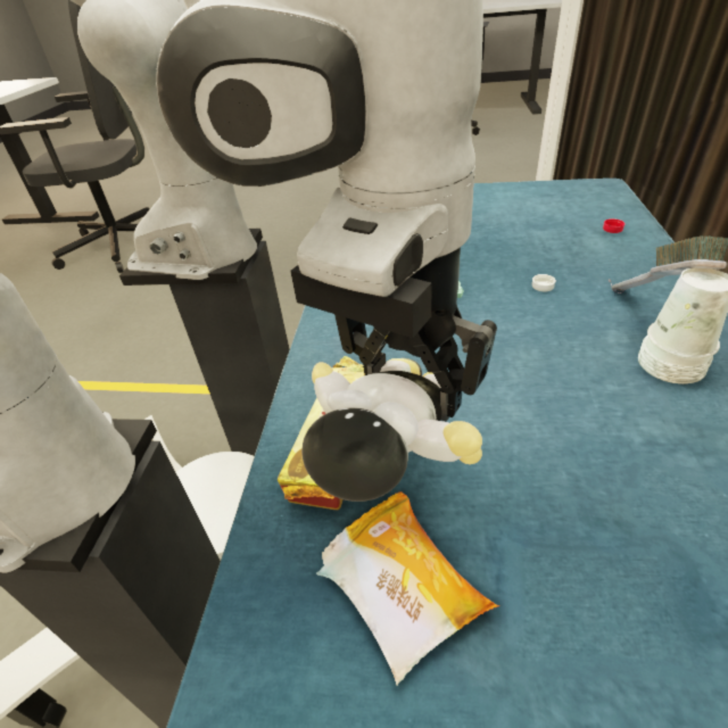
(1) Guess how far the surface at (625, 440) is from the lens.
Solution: I'd estimate 508 mm.
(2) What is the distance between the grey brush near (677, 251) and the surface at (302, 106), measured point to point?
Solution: It comes to 492 mm.
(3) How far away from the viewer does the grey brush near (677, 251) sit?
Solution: Close to 558 mm.
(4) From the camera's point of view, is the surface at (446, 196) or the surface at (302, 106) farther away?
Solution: Farther: the surface at (446, 196)
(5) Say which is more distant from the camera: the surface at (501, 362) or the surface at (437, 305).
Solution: The surface at (501, 362), by depth.
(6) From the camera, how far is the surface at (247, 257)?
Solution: Depth: 858 mm.
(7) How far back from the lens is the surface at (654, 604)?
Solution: Around 384 mm.
